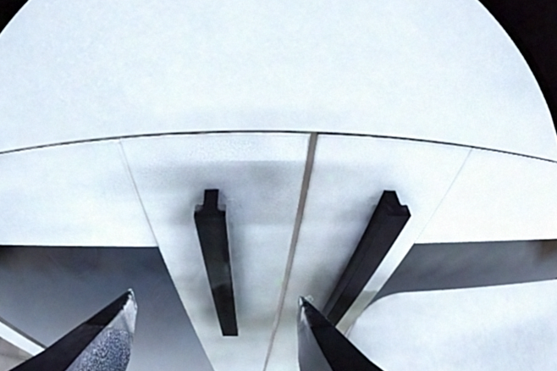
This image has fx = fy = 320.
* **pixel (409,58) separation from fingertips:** 10.6 cm.
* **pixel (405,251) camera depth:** 17.1 cm.
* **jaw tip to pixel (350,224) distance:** 7.9 cm.
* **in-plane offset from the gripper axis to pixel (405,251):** Right: 10.5 cm, down: 1.3 cm.
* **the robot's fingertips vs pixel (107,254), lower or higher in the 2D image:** Lower.
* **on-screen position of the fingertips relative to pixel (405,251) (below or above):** Below.
